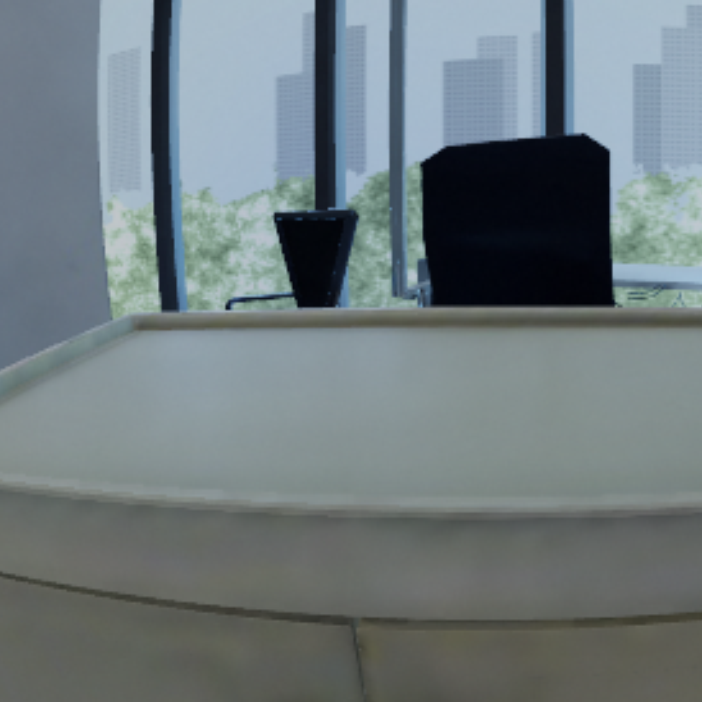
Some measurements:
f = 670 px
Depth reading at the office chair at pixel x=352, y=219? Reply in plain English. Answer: Measured from the camera, the office chair at pixel x=352, y=219 is 199.8 centimeters away.
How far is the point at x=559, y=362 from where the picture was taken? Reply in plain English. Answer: The point at x=559, y=362 sits 22.1 centimeters from the camera.
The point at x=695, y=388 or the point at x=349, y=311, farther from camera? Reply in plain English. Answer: As for the point at x=695, y=388 and the point at x=349, y=311, the farther away is the point at x=349, y=311.
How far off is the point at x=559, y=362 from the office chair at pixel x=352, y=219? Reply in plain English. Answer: The distance separating the office chair at pixel x=352, y=219 and the point at x=559, y=362 is roughly 182.3 centimeters.
